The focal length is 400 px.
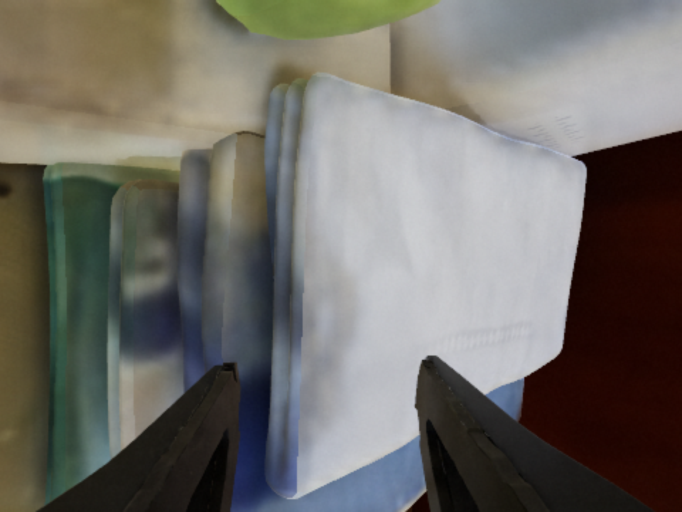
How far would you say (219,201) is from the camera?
0.114 metres

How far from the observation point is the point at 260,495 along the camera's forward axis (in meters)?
0.125

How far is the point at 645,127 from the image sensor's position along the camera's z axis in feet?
0.619

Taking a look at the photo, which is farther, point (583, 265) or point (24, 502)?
point (583, 265)

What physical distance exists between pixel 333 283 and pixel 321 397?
3.4cm

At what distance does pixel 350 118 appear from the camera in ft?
0.367

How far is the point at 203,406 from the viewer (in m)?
0.072

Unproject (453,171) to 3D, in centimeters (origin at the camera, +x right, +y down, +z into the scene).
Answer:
(4.2, -3.2, 15.1)

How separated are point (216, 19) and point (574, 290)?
0.304 meters

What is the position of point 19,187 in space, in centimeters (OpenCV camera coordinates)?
(-11.5, -2.5, 14.0)

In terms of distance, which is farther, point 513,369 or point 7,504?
point 513,369

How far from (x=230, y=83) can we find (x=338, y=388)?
0.096 m

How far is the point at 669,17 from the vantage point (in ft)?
0.384

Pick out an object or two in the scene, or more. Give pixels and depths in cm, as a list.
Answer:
- white towel [439, 211]: 14.7 cm

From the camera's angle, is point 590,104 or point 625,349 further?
point 625,349

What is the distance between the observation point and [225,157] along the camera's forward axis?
11.5 cm

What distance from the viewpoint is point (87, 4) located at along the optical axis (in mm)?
86

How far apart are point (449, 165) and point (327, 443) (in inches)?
4.11
